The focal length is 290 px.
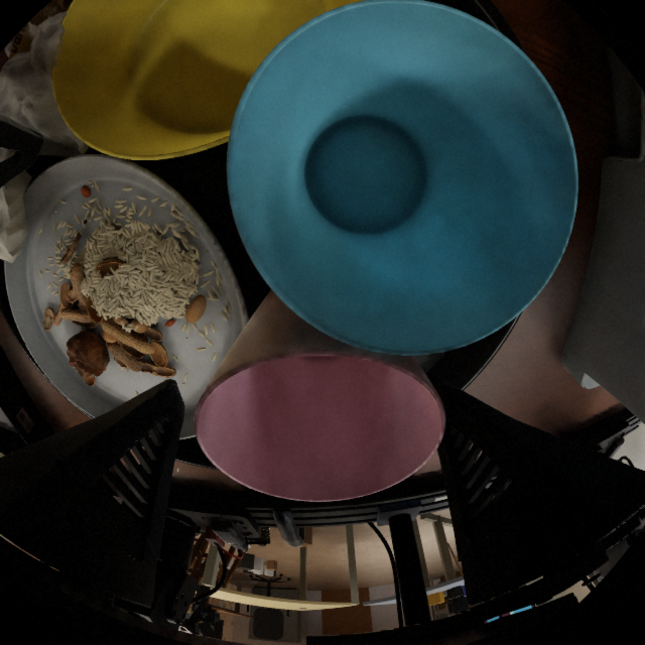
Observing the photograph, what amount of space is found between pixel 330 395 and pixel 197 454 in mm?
130

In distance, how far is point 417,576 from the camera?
0.580ft

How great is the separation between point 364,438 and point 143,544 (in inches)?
3.74

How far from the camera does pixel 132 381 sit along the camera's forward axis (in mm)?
171

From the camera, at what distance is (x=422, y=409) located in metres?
0.092

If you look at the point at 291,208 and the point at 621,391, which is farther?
the point at 621,391

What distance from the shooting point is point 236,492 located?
0.252 m

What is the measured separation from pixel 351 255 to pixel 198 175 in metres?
0.082

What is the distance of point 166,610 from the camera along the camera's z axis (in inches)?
5.18

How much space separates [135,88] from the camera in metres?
0.084

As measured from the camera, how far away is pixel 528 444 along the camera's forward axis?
49mm

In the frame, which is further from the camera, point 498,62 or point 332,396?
point 332,396

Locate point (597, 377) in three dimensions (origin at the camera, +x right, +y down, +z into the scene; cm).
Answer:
(19.3, 3.9, 13.6)

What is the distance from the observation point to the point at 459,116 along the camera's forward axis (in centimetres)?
6.8

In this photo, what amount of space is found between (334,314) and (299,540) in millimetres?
301

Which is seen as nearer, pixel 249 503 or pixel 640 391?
pixel 640 391

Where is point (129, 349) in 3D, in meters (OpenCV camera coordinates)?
(-0.118, 0.016, 0.150)
